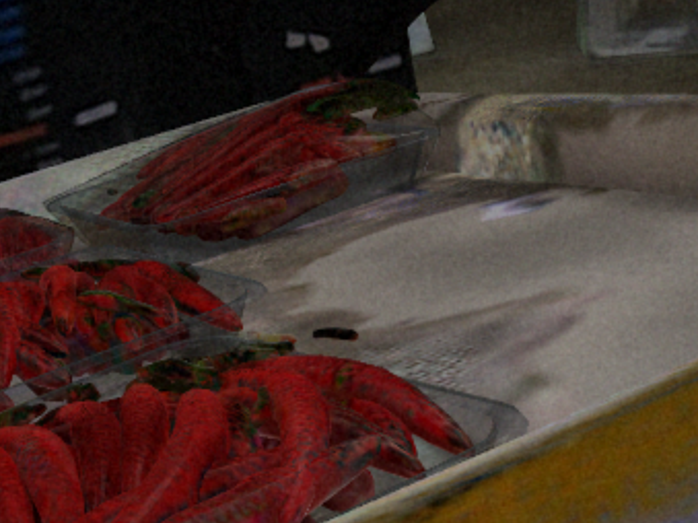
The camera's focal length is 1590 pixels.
Q1. Does the camera see the spot at pixel <17, 202> from a shorter distance than the spot at pixel <530, 155>?
A1. no

Q2. Can you tell how far the chili tray at <291, 138> is from the camera? I need it in cm.
A2. 54.8

Q3. Figure out the depth difference between the spot at pixel <322, 252> and the closer spot at pixel <596, 311>
I need it in cm.
A3. 12.4

Q4. quick q: the spot at pixel <466, 110> farther from cam than the spot at pixel <369, 489>?
A4. yes

Q5. Estimate the real-world distance between the spot at pixel <596, 311> and the chili tray at <291, 138>. I need it in cm.
A5. 19.3

Q6. How much distance separates the camera from the spot at pixel <340, 270>? I need it in cm.
A6. 47.5

